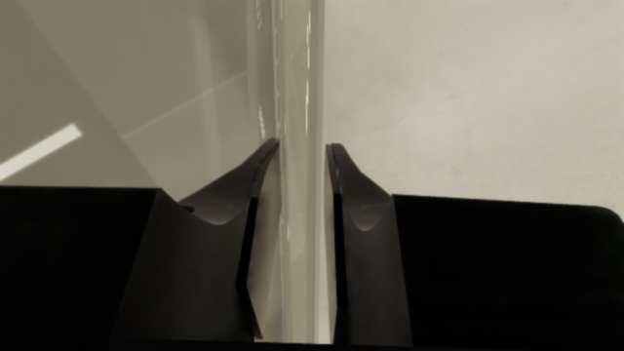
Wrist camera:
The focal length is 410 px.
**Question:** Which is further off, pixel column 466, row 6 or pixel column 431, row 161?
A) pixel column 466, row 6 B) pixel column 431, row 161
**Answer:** B

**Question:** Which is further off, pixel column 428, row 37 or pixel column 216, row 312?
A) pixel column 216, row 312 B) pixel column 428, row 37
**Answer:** B

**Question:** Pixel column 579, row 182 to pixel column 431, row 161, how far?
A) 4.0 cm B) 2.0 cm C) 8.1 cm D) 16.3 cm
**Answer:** C

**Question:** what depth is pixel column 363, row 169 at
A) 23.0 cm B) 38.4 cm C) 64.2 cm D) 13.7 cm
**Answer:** A

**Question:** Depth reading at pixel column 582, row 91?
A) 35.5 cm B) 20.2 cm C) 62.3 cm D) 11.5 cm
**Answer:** B

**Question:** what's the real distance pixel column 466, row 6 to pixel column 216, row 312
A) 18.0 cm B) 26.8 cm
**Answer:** A

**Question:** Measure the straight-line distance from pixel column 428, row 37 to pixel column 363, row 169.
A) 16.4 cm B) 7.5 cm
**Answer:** B

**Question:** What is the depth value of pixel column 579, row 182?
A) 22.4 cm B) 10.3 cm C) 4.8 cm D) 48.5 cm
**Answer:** A

